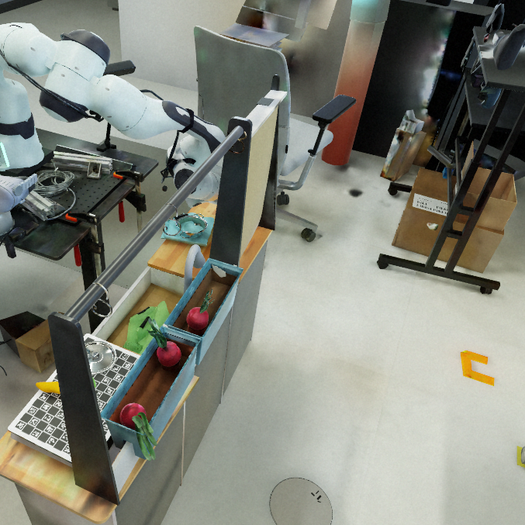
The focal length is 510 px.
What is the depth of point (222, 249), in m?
1.39
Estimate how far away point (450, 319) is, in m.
2.21
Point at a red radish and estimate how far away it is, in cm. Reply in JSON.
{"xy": [201, 319], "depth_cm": 116.4}
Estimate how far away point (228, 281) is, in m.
1.32
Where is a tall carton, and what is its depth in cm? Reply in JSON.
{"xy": [407, 141], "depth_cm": 290.8}
